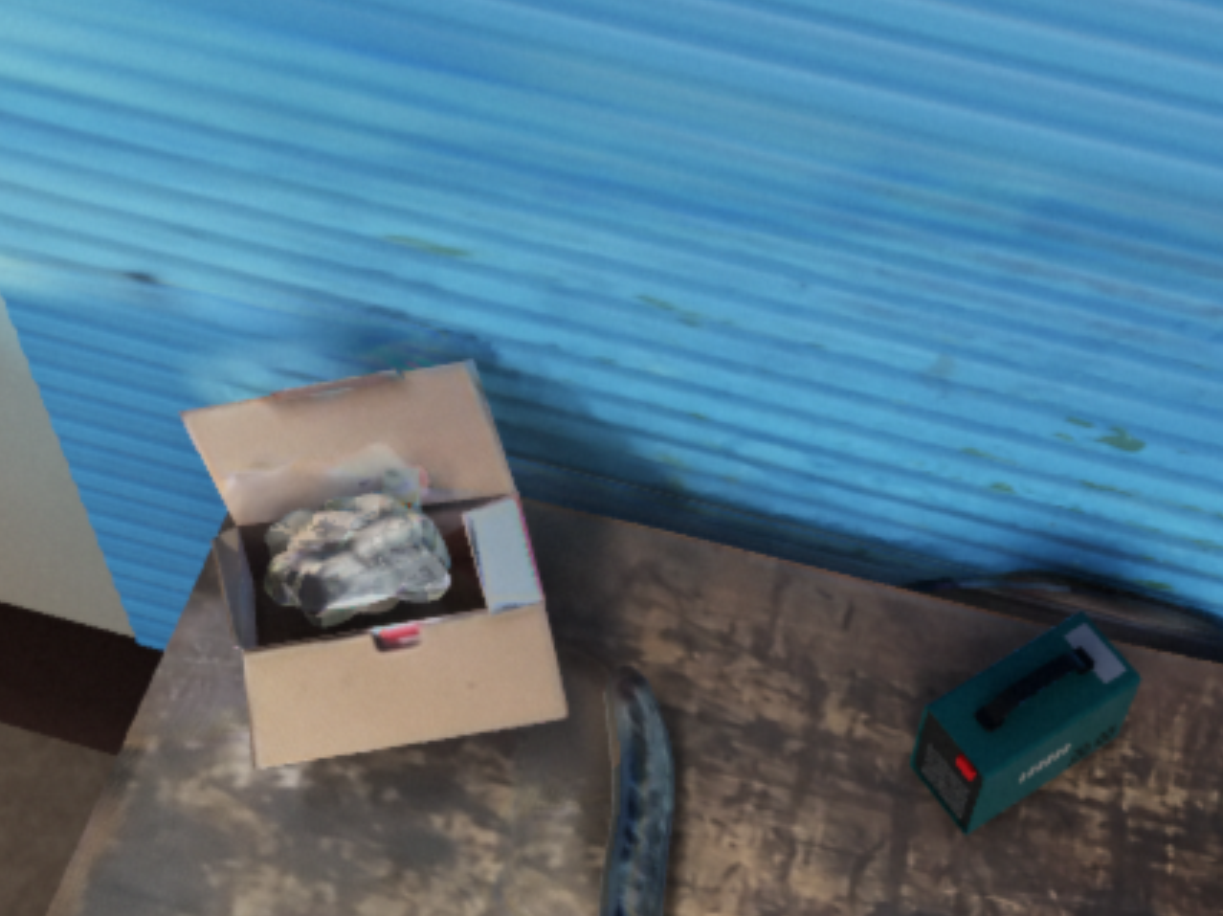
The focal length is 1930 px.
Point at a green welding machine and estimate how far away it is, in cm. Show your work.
Location: (1075, 696)
Endpoints: (924, 785), (1121, 655)
Size in pixels = sqrt((1121 - 924)**2 + (785 - 655)**2) = 236 px
Physical size ~ 26.7 cm
Depth = focal length * physical size / size in pixels = 1930 * 26.7 / 236 = 218.4 cm
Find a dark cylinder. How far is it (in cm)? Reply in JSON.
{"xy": [635, 894], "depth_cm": 204.1}
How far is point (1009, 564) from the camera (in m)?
2.425
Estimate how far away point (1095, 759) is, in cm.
224.7
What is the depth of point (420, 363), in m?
2.404
